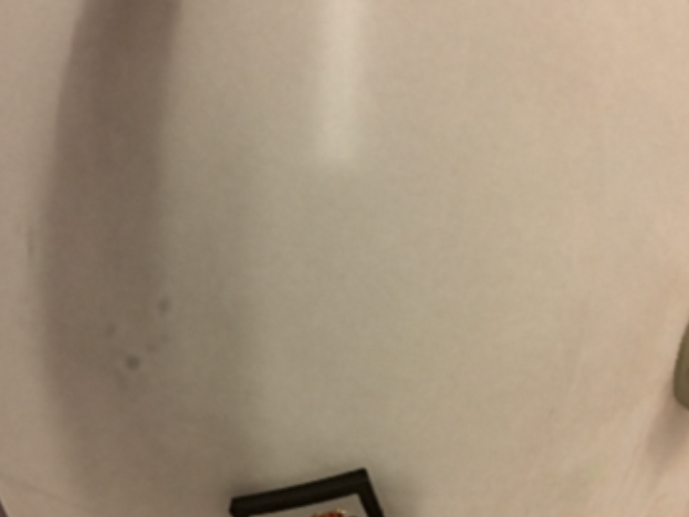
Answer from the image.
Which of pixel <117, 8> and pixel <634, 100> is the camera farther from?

Pixel <634, 100>

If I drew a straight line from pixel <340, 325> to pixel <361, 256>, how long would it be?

0.028 m

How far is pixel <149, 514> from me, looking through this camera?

0.142 m

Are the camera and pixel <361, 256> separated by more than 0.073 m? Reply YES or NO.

YES

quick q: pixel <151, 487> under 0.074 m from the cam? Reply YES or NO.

NO

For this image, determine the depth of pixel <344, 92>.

0.133 m

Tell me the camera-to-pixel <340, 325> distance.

0.141 m

